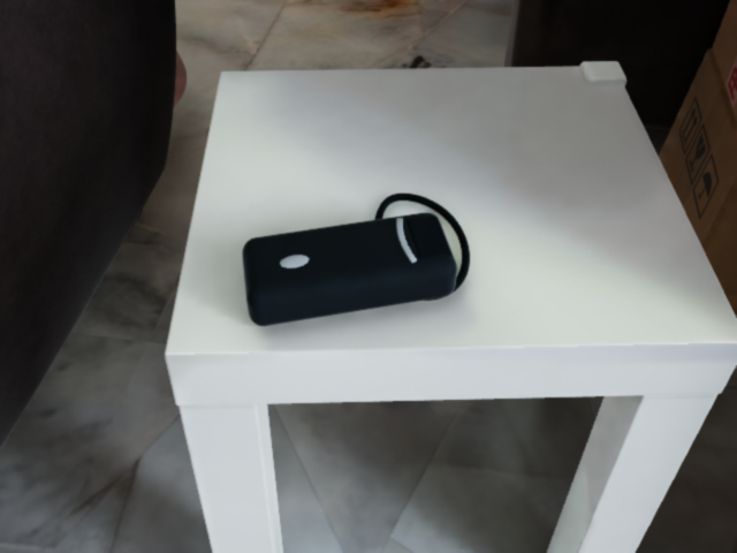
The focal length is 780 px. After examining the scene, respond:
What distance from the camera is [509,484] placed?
783mm

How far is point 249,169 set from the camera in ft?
1.86

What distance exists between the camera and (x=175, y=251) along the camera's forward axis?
1.02 meters

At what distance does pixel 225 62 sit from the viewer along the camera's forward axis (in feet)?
4.49

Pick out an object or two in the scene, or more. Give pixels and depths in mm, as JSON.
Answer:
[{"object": "black portable speaker", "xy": [384, 252], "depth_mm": 462}]

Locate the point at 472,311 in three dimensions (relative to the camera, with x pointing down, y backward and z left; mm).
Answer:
(21, -470, -63)

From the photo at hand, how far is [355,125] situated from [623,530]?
14.73 inches

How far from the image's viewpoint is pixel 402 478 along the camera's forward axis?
78.6 centimetres

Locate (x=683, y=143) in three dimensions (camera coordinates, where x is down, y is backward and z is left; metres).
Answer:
(-0.161, -0.947, -0.381)

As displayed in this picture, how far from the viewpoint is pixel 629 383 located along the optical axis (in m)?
0.48

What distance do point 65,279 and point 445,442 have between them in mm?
412

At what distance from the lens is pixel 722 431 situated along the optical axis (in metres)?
0.83

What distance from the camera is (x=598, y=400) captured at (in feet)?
2.81

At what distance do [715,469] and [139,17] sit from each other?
28.86 inches

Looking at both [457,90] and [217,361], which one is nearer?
[217,361]

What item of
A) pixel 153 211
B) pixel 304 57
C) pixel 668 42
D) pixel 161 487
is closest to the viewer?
pixel 161 487

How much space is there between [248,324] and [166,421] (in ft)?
1.37

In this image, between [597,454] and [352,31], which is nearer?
[597,454]
